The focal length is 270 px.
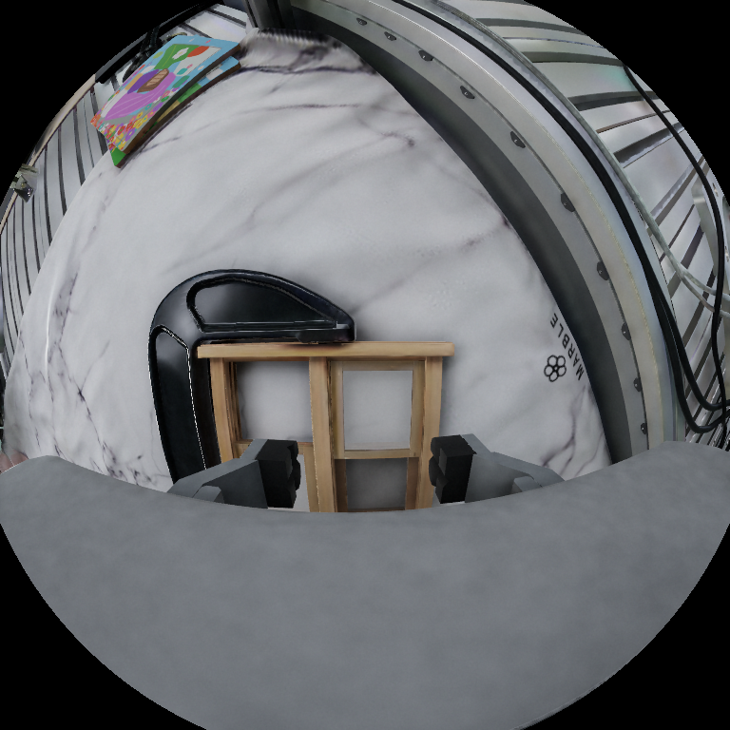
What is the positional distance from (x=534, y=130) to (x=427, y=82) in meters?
0.081

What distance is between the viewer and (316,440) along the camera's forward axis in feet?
0.494

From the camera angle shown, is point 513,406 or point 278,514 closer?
point 278,514

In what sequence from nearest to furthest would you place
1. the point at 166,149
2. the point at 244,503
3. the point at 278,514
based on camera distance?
the point at 278,514 < the point at 244,503 < the point at 166,149

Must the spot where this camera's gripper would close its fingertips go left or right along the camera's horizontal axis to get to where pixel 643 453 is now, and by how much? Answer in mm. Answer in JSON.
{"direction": "right", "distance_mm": 72}

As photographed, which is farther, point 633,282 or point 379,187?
point 379,187

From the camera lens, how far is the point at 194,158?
0.133 m

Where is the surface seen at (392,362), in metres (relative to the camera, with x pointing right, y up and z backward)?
(0.015, 0.001, -0.150)

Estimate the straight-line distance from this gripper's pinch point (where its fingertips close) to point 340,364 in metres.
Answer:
0.067

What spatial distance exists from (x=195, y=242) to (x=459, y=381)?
19.4cm

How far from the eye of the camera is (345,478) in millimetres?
164

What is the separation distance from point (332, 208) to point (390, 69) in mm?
125

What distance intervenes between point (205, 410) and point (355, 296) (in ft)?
0.381

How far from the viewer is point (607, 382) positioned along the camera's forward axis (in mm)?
146

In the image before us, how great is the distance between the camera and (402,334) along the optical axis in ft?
0.516

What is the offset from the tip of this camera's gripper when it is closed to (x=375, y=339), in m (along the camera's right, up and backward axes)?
(0.006, 0.047, -0.066)

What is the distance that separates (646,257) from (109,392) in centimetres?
37.6

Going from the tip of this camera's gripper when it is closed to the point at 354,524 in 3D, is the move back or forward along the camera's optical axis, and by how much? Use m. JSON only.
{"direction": "back", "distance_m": 0.056}

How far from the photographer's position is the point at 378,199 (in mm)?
143

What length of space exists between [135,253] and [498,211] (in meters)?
0.262

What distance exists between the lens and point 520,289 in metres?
0.147

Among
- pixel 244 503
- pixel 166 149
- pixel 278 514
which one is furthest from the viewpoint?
pixel 166 149

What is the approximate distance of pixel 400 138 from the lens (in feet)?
0.438

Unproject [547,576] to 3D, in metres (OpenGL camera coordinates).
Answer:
(0.023, -0.026, -0.022)

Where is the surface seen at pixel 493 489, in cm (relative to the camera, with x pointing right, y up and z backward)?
(3.7, -3.6, -6.7)

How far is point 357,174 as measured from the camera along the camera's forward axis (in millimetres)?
140
